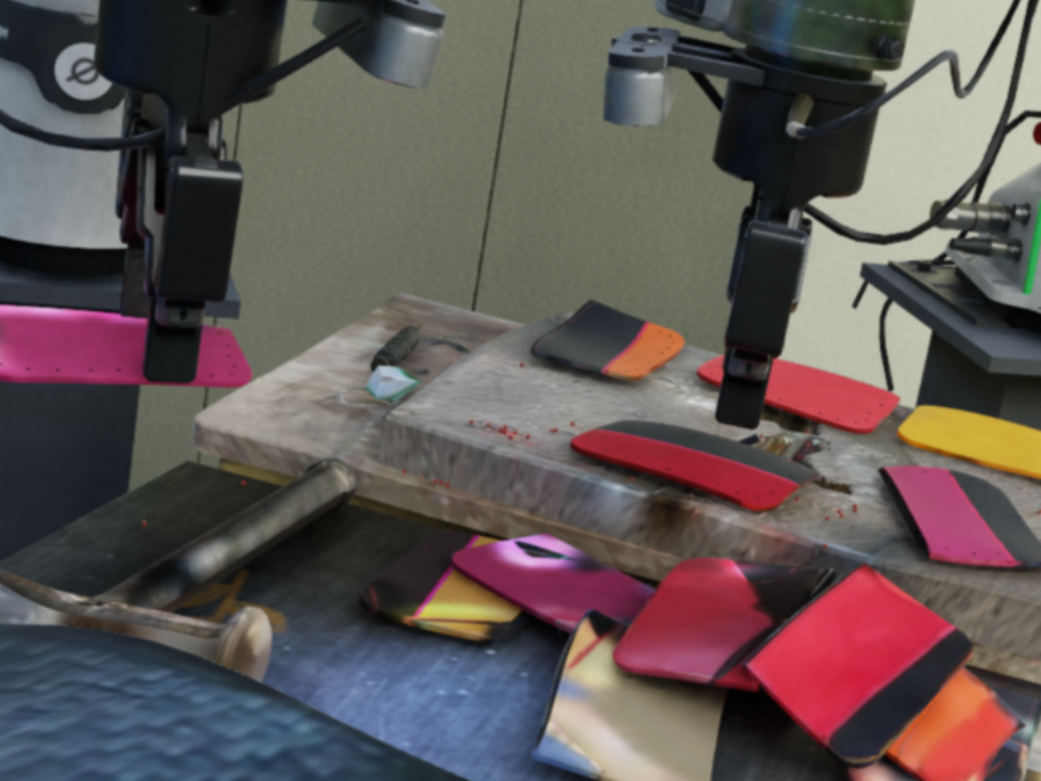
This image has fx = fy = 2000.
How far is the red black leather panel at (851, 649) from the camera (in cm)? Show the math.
Physical size: about 7.0 cm
Opposite edges: (806, 604), (918, 716)
Size in the image = sqrt((918 - 806)^2 + (716 - 604)^2) = 158 px
Depth = focal length * physical size / size in the image = 2000 * 7.0 / 158 = 88.6 cm
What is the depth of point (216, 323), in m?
2.302
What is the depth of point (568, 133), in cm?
216.8
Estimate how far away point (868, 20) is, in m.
0.925
